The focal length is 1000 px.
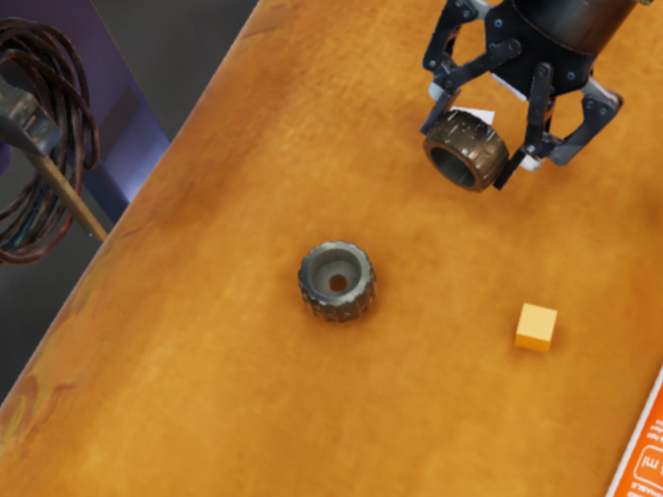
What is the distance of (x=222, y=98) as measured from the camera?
3.062 ft

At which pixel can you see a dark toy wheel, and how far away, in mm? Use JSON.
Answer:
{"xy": [472, 161], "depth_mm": 708}

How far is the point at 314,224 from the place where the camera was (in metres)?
0.829

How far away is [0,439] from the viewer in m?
0.827

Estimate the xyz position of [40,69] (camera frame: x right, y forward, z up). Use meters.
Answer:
(-0.196, 0.683, 0.121)

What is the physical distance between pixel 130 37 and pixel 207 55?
0.134 meters

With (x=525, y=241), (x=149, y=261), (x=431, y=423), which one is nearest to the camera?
(x=431, y=423)

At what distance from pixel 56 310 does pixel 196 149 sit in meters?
0.538

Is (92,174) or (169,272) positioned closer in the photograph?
(169,272)

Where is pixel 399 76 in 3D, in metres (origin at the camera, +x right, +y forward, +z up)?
(0.060, 0.882, 0.152)

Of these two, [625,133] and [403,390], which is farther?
[625,133]

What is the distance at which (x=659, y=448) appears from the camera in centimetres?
66.8

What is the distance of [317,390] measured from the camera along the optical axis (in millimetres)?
763

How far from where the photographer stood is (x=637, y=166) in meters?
0.814

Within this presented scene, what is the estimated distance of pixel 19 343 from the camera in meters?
1.339

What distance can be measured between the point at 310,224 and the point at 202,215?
0.320ft

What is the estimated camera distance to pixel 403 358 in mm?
767

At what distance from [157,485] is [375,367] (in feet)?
0.608
